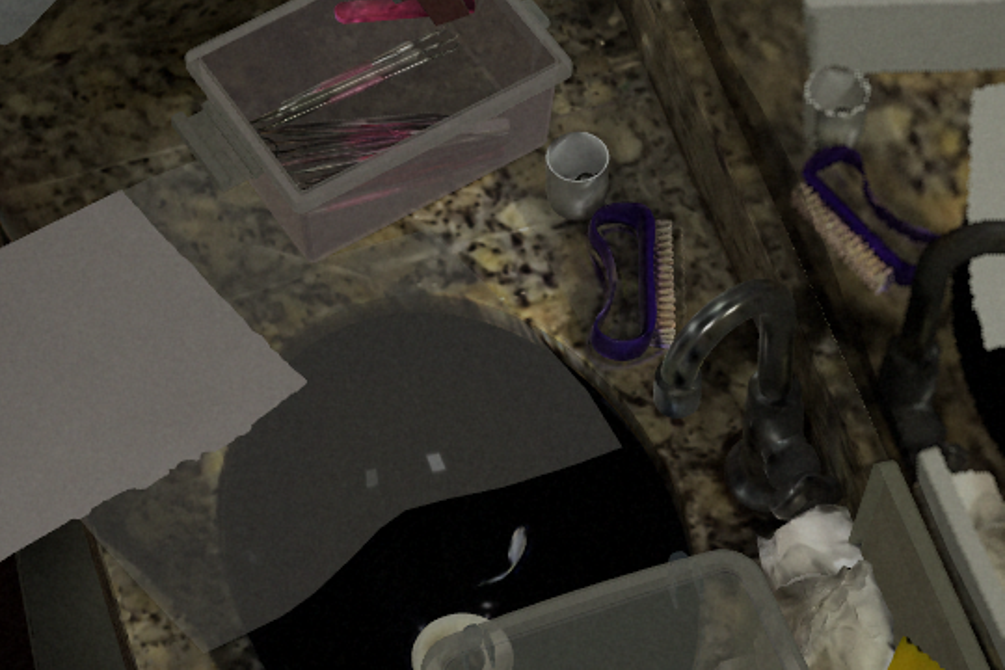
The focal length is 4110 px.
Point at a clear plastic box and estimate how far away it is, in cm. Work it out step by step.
Position in the image: (523, 84)
Edges: (210, 178), (539, 9)
Span in pixels = sqrt((539 - 210)**2 + (178 - 9)**2) = 370 px
Real span ~ 22.6 cm
Depth = focal length * real span / span in pixels = 4110 * 22.6 / 370 = 251.0 cm
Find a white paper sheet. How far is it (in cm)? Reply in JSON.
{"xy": [49, 425], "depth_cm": 237.2}
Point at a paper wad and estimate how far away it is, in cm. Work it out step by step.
Position in the image: (797, 551)
Edges: (795, 517), (820, 576)
Span in pixels = sqrt((820 - 795)**2 + (576 - 517)**2) = 64 px
Real span ~ 3.5 cm
Depth = focal length * real span / span in pixels = 4110 * 3.5 / 64 = 224.8 cm
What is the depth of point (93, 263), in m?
2.44
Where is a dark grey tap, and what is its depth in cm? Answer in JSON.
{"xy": [775, 456], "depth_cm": 227.5}
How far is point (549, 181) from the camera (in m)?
2.43
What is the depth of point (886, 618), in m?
2.21
